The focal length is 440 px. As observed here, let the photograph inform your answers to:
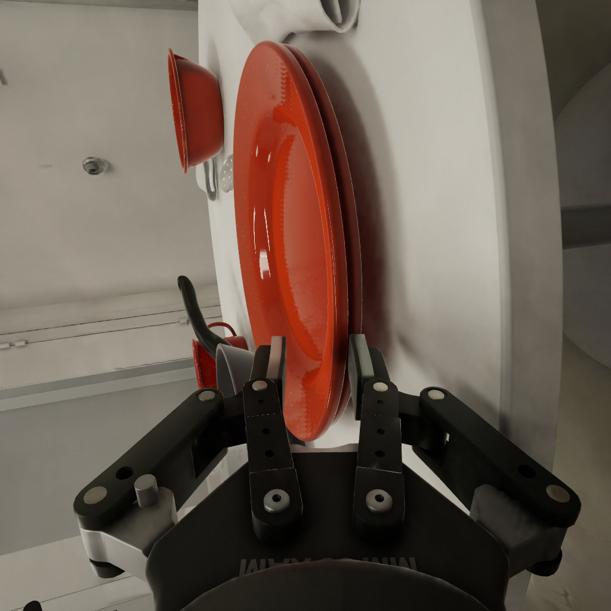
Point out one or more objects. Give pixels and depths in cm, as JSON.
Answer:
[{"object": "red bowl", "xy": [200, 142], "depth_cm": 61.3}, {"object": "red plate", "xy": [289, 175], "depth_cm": 30.8}]

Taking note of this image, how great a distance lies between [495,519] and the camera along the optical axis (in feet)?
0.378

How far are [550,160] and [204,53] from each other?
719 millimetres

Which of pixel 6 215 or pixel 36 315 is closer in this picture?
pixel 6 215

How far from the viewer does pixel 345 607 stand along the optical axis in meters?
0.067

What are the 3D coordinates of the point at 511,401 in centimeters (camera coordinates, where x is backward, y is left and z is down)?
(-15.1, -7.0, 3.3)

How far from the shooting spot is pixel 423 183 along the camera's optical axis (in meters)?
0.178

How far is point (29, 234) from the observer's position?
1.423 meters

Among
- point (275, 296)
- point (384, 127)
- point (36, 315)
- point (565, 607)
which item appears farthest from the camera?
point (36, 315)

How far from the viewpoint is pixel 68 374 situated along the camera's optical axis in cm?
178.5

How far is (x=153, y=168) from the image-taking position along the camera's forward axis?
129.5 centimetres

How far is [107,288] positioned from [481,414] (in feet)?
6.209

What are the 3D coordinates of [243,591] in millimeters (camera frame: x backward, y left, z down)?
(-72, 10, 47)

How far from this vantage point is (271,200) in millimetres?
377

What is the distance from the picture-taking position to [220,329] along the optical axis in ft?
6.551

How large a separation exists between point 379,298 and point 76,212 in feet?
4.620

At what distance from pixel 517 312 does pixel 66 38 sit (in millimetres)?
1102

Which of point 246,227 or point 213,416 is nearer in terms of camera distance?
point 213,416
